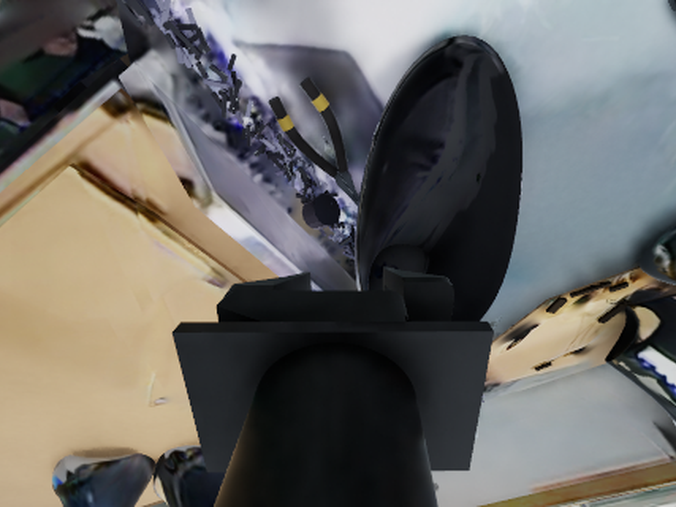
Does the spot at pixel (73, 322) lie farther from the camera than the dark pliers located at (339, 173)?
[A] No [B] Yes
[B]
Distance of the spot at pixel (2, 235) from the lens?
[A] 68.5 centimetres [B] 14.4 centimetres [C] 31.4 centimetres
[C]
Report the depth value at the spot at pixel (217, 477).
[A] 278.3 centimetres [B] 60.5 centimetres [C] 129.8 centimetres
[B]
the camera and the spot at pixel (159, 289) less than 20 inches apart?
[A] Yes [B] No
[A]
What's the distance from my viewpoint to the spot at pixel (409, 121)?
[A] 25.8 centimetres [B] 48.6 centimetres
[A]
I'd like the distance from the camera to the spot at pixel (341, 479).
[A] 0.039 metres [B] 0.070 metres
[B]
